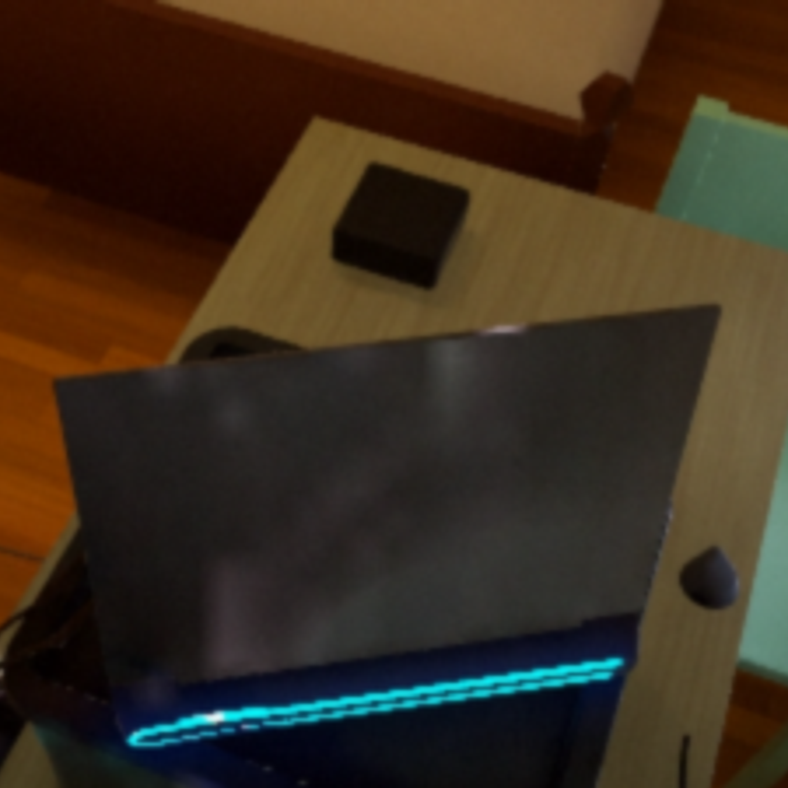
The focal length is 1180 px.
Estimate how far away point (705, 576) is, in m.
1.043
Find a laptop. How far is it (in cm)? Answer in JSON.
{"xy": [418, 453], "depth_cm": 65.2}
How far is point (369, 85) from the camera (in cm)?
178.4
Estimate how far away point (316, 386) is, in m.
0.609
